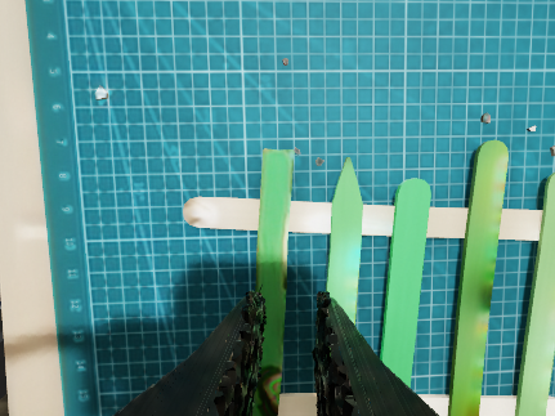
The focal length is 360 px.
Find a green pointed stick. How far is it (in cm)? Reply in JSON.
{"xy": [340, 250], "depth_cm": 11.2}
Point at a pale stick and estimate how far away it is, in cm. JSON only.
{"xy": [193, 210], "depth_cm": 11.0}
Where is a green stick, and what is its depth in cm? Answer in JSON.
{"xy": [469, 334], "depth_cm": 11.8}
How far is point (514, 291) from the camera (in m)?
0.122
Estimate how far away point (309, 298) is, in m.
0.118
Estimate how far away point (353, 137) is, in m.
0.113
